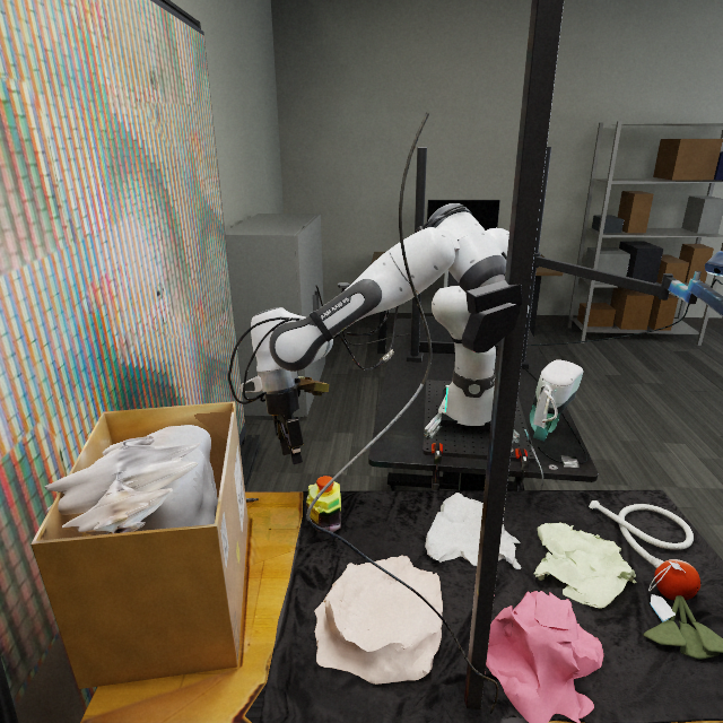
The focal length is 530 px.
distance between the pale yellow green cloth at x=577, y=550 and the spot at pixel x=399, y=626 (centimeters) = 45.0
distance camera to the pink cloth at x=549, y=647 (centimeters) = 84.2
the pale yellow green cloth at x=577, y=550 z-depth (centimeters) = 112.5
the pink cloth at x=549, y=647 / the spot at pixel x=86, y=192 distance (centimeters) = 140.2
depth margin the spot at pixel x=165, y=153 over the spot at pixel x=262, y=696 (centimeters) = 100.6
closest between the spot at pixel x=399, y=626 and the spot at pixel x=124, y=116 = spot at pixel x=399, y=626
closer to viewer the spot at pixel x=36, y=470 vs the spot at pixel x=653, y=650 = spot at pixel x=653, y=650
